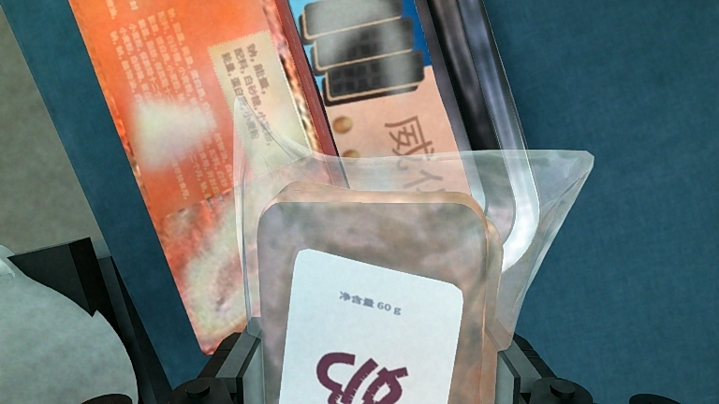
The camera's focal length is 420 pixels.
Give the depth of pixel [171, 127] relative to the camera. Round it. -> About 19 cm.
Pixel [319, 40] or pixel [448, 21], which one's closer? -> Pixel [319, 40] is closer to the camera.
So how far away from us is pixel [404, 328] in this picture? Round it. -> 11 cm or so.
Which is at less depth: pixel [370, 89] or pixel [69, 339]? -> I'd say pixel [370, 89].
Measure how far pixel [404, 328] and pixel [344, 56] are from each other. Round it. -> Approximately 12 cm.
